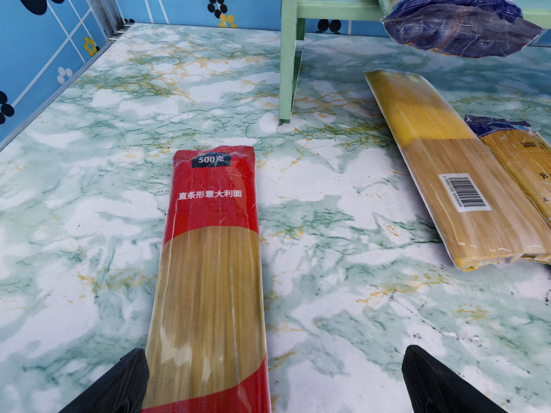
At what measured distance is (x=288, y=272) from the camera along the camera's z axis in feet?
0.69

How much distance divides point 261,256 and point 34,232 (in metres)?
0.21

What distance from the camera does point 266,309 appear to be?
195 millimetres

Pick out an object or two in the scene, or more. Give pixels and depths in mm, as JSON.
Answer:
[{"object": "yellow pasta bag", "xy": [445, 161], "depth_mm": 235}]

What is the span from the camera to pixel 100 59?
0.40 metres

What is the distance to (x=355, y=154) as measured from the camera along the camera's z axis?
0.29 metres

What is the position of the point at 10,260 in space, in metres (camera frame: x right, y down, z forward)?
(-0.232, 0.047, 0.210)

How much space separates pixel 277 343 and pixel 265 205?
0.390ft

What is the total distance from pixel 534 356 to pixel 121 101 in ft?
1.59

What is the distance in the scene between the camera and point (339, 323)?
0.19 m

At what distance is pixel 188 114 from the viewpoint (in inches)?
12.74

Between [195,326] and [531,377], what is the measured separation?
22.3cm

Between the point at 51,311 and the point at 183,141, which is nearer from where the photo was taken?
the point at 51,311

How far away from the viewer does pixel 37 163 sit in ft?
0.89

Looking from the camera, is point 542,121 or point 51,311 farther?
point 542,121

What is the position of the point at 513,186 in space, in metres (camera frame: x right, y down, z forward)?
(0.199, -0.017, 0.226)

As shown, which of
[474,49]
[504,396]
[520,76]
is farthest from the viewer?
[520,76]

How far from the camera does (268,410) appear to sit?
14.2 centimetres
